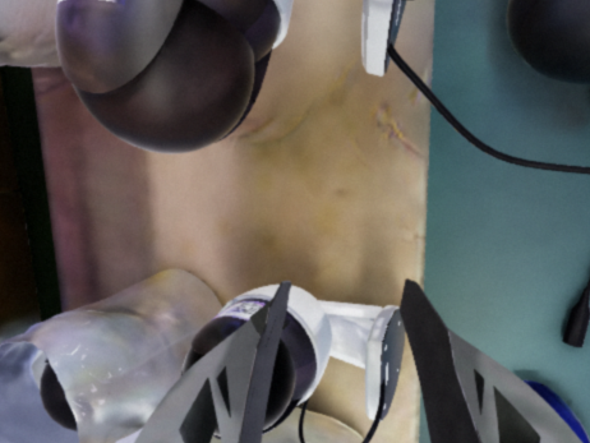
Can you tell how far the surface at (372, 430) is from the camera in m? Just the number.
0.267

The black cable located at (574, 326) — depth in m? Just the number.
0.321

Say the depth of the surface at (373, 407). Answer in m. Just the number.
0.297

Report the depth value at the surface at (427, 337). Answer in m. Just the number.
0.086

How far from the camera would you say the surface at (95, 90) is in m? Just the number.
0.172

